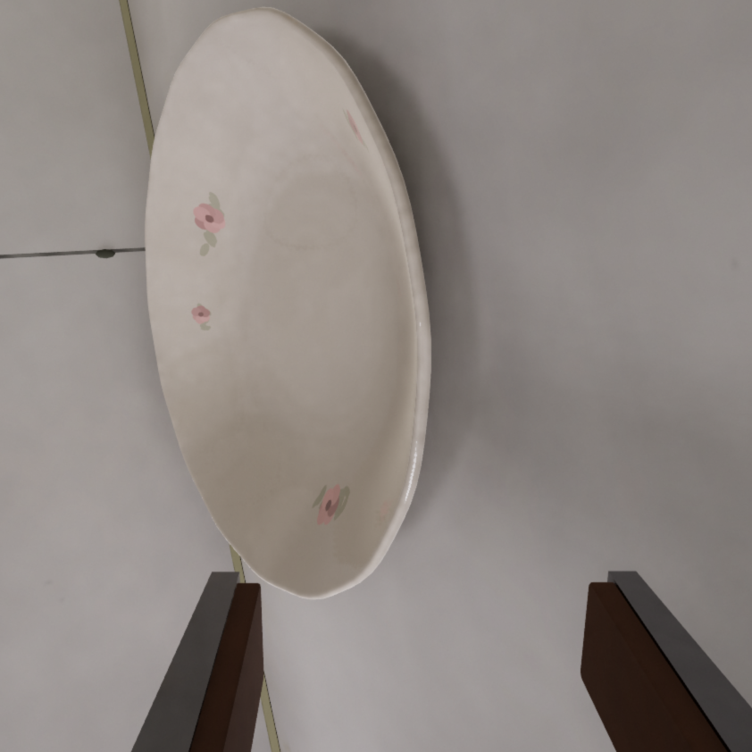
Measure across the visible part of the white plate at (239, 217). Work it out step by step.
Real size ≈ 17.6 cm
Edges: (239, 11), (336, 593)
Size in pixels = √((336 − 239)² + (593 − 11)²) = 590 px
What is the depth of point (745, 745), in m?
0.061
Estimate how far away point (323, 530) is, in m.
0.221
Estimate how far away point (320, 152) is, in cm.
21.6
